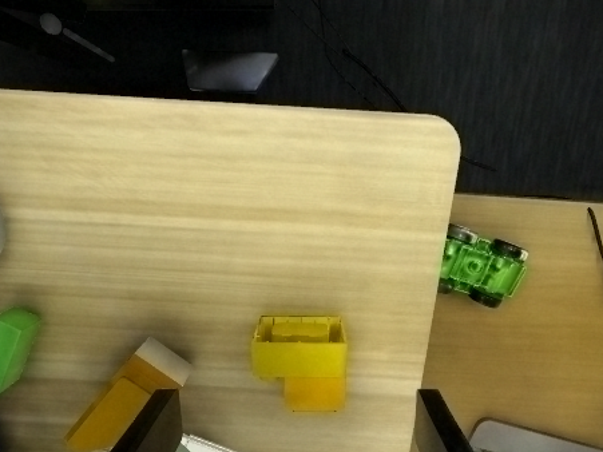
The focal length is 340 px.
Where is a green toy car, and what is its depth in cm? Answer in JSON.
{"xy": [488, 286], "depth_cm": 31.5}
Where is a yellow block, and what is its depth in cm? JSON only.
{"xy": [316, 337], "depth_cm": 17.8}
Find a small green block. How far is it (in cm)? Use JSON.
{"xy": [10, 337], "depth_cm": 18.7}
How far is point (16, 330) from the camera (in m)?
0.19
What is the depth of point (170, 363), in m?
0.20
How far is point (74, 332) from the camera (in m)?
0.20
